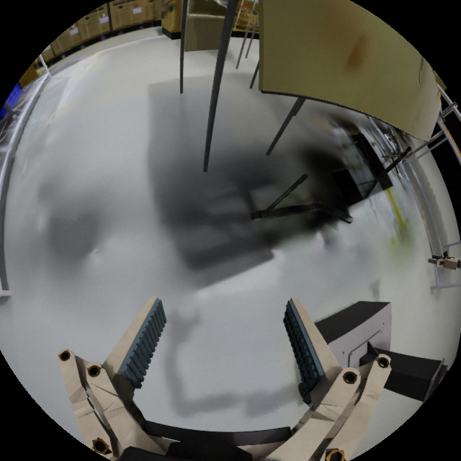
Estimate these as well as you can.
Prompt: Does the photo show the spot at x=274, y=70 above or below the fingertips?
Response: The spot at x=274, y=70 appears above the fingertips in the photo.

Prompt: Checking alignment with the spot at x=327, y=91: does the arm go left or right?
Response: Hmm, right.

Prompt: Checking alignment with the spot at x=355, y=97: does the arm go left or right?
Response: Hmm, right.

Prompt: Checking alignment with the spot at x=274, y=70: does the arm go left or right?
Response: Hmm, right.

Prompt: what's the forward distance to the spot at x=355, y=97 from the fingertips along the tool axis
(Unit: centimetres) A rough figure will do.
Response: That'd be 7cm.

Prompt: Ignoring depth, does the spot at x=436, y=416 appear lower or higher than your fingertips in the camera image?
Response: In the camera image, the spot at x=436, y=416 appears lower than the fingertips.

